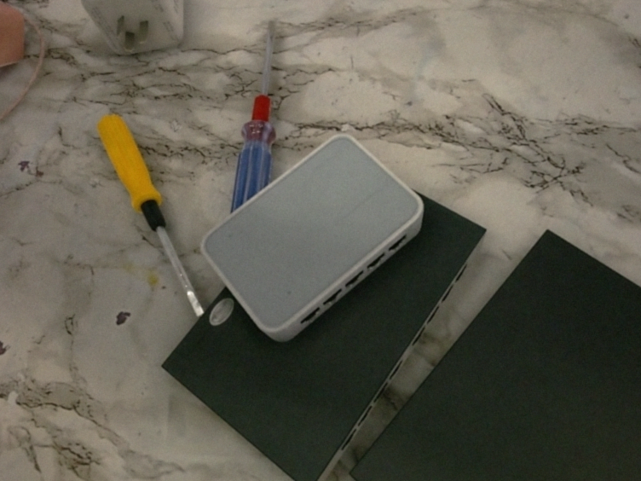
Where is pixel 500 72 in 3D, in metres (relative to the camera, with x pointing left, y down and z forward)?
(-0.121, -0.113, 0.350)

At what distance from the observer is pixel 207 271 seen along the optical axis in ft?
1.053

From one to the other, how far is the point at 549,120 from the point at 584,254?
0.106 metres

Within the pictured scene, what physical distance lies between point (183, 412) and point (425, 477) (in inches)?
5.30

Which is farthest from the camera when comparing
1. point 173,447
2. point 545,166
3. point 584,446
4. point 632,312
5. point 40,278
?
point 40,278

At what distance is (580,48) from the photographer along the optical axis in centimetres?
34.8

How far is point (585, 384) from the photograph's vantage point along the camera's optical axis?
239mm

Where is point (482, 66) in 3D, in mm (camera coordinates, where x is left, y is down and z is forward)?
(-110, -118, 354)

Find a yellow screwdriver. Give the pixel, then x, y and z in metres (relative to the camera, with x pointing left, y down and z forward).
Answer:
(116, 143), at (0.137, -0.065, 0.348)

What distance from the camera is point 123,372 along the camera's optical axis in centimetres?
30.2

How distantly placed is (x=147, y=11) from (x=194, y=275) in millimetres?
198

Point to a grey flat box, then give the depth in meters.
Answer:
[268,268], 0.261 meters

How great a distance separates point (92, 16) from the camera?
14.63 inches

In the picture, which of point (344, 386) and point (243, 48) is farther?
point (243, 48)

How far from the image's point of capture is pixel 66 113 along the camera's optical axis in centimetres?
39.4

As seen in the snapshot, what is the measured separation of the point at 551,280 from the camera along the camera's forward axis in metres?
0.261

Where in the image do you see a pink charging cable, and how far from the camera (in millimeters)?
(40, 61), 417 millimeters

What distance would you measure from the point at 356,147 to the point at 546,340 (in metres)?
0.136

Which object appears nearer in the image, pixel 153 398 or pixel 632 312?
pixel 632 312

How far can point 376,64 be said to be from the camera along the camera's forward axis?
0.369m

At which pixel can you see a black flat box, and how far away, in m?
(352, 341), 0.263 m
